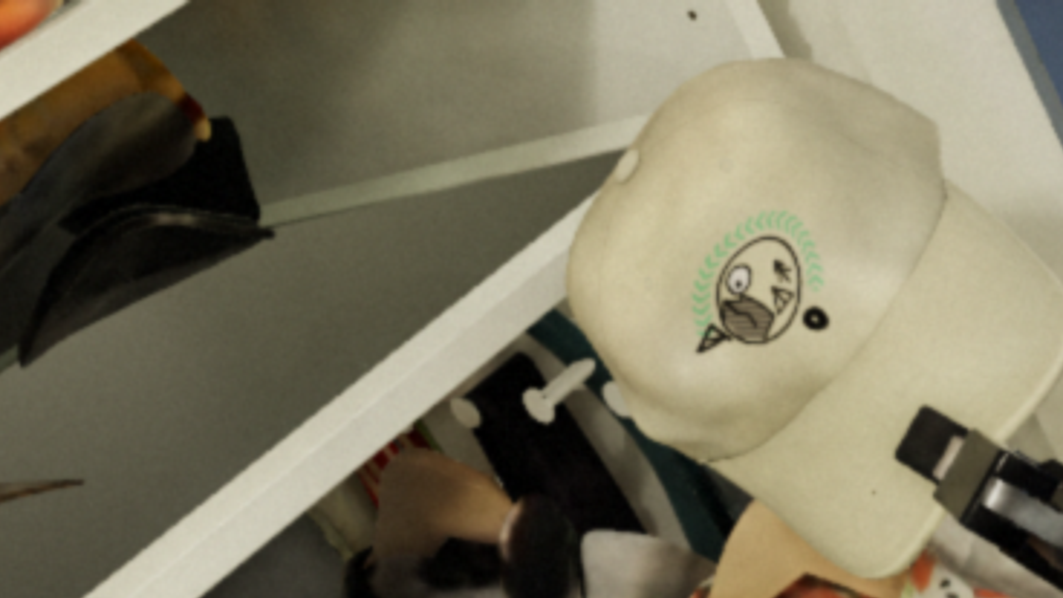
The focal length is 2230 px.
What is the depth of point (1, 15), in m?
0.85
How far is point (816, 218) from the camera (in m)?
0.81
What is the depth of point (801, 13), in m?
1.08
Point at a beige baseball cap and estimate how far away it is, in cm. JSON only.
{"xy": [816, 244], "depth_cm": 81.3}
